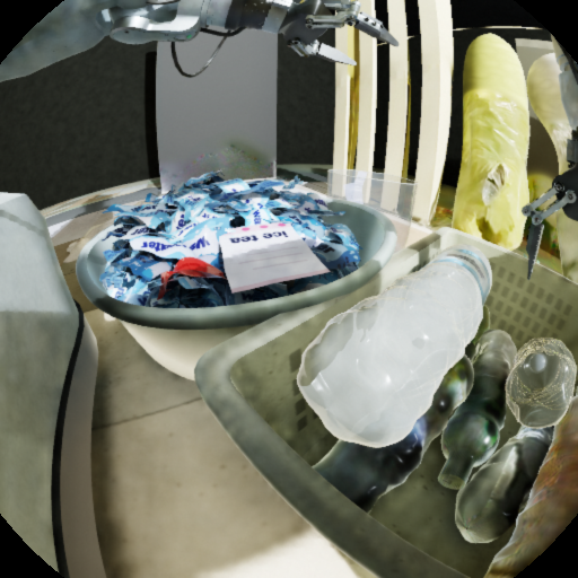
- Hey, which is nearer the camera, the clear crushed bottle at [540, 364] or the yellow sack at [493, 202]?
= clear crushed bottle
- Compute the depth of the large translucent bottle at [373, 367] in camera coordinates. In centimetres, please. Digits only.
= 12.2
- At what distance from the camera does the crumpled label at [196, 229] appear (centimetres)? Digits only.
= 25.2
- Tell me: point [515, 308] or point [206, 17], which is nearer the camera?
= point [206, 17]
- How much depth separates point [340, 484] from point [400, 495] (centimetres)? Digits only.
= 2.4
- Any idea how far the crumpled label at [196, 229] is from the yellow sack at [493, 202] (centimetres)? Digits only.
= 81.5
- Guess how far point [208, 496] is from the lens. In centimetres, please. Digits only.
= 16.1
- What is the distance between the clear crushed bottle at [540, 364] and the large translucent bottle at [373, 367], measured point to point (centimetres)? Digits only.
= 14.8
